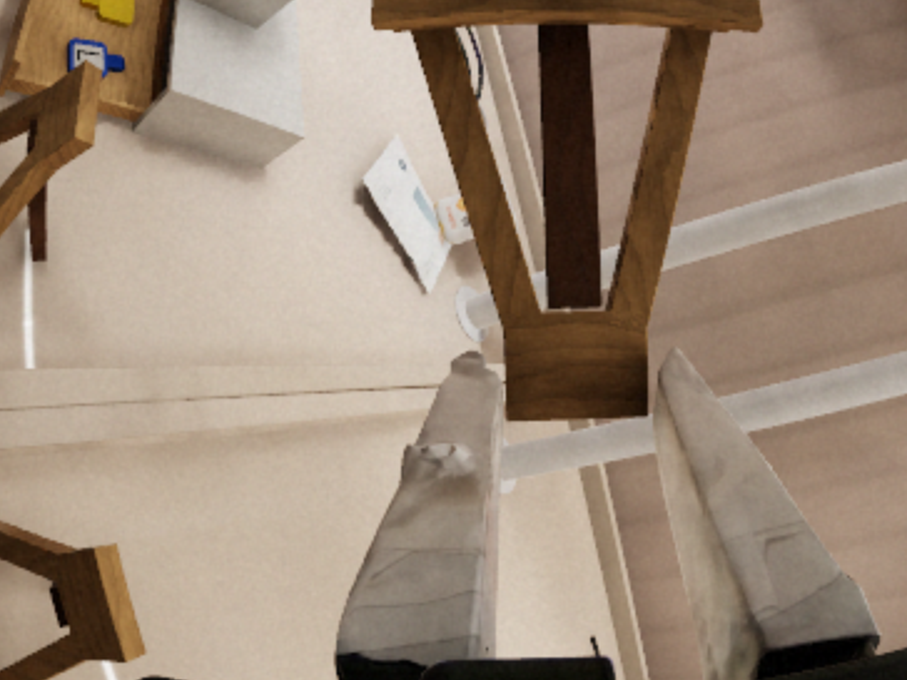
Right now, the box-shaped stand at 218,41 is 314 millimetres from the gripper tips.
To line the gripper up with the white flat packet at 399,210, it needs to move 111 millimetres to the left.
